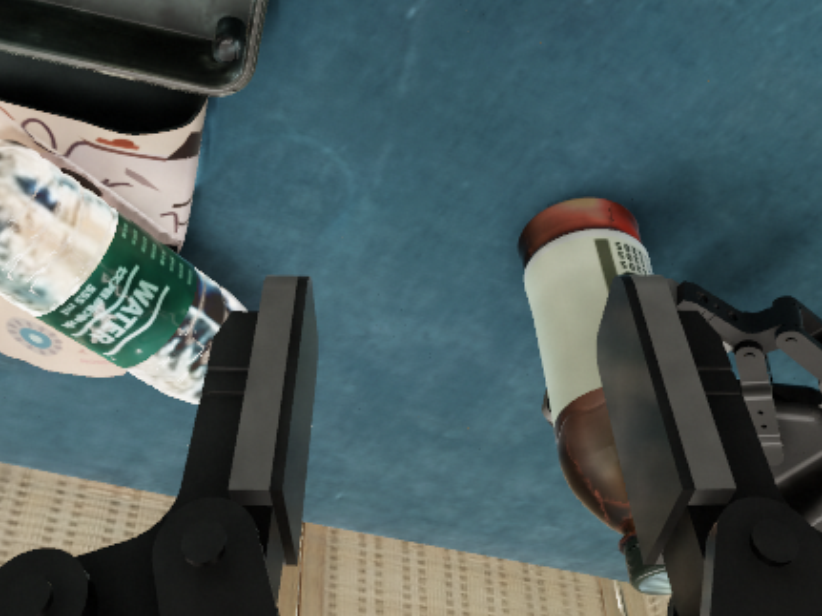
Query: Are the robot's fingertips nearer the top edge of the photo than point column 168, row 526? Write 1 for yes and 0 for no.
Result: 1.
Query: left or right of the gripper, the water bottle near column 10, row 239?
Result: From what I can see, left.
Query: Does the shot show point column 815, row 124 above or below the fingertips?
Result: Point column 815, row 124 appears above the fingertips in the shot.
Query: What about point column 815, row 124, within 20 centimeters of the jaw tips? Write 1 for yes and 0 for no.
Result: 0
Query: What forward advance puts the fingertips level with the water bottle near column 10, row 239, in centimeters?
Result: Still 17 centimeters.
